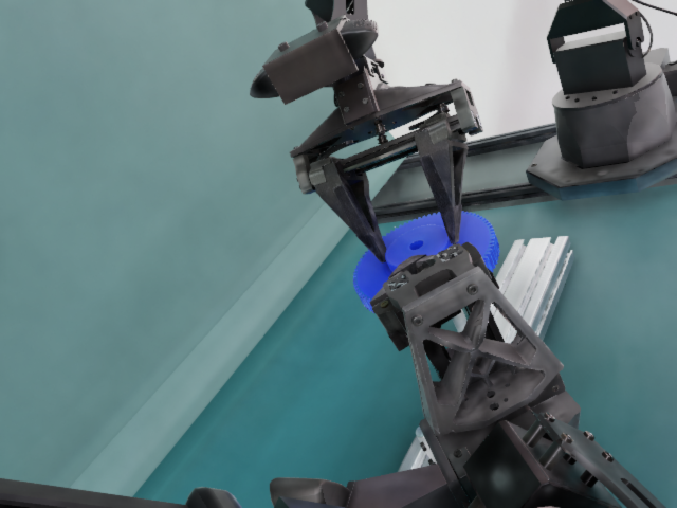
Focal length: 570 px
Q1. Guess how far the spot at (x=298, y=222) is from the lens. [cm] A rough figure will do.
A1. 85

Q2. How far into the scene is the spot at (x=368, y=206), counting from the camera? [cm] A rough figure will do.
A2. 48

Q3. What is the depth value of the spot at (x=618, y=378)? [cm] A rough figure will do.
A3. 47

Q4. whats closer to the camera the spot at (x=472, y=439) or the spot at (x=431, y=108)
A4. spot at (x=472, y=439)

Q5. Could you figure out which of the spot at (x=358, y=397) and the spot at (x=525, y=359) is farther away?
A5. spot at (x=358, y=397)

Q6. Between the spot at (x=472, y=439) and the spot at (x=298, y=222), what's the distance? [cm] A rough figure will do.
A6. 61

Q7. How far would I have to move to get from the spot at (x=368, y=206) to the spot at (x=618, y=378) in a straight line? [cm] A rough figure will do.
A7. 25

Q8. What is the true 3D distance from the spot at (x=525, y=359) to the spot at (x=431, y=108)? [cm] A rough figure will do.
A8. 26

